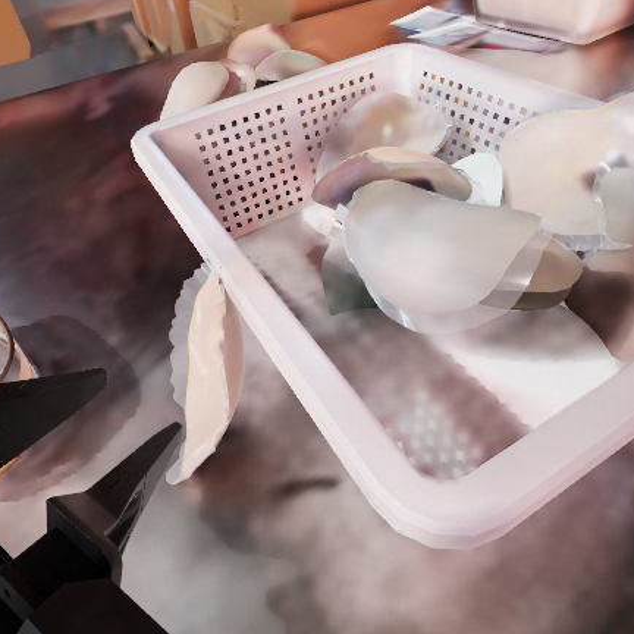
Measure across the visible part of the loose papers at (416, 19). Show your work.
True span ≈ 14.8 cm
Edges: (390, 24), (462, 13)
Span in pixels = √((462 - 390)² + (24 - 13)²) = 73 px
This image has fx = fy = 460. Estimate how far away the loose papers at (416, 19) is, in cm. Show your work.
Distance from the camera = focal length × true span / span in pixels = 460 × 14.8 / 73 = 93.3 cm
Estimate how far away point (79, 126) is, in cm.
75.3
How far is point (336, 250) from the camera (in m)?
0.386
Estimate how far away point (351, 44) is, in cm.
88.2
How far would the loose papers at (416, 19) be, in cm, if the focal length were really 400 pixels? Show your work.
Distance from the camera = focal length × true span / span in pixels = 400 × 14.8 / 73 = 81.1 cm
